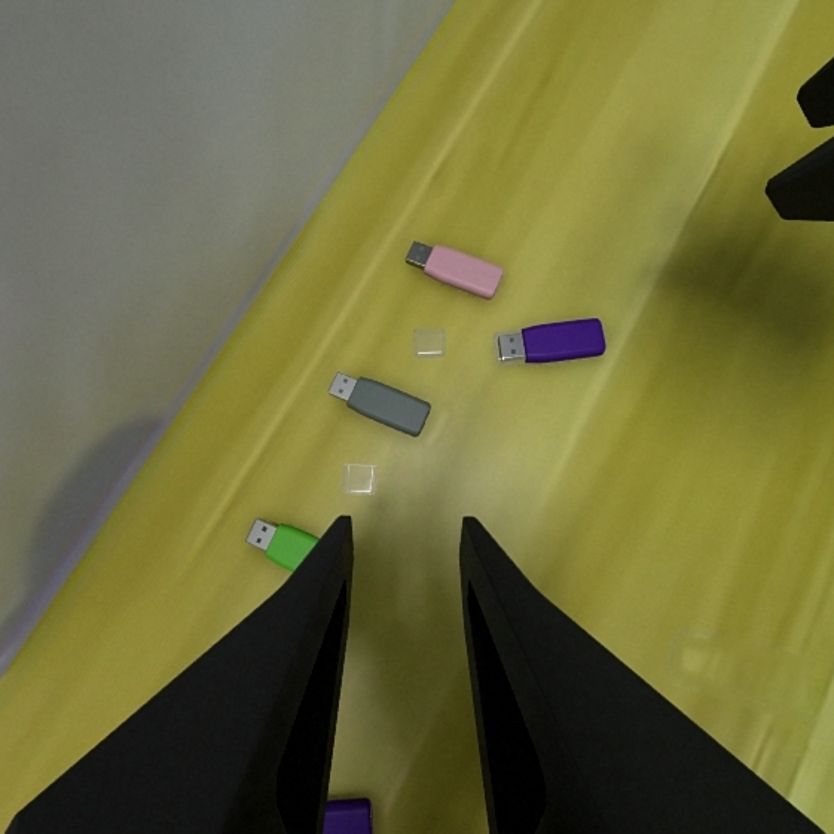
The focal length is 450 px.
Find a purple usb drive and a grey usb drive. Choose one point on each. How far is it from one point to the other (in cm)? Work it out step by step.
Purple usb drive: pixel (567, 335), depth ≈ 22.5 cm
Grey usb drive: pixel (385, 402), depth ≈ 22.2 cm
Gap across the image ≈ 9.6 cm
Depth gap = 22.5 − 22.2 = 0.3 cm
Distance = √(gap across the image² + depth gap²) = √(9.6² + 0.3²) = 9.6 cm
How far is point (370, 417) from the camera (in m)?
0.222
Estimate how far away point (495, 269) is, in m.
0.234
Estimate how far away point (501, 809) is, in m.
0.079
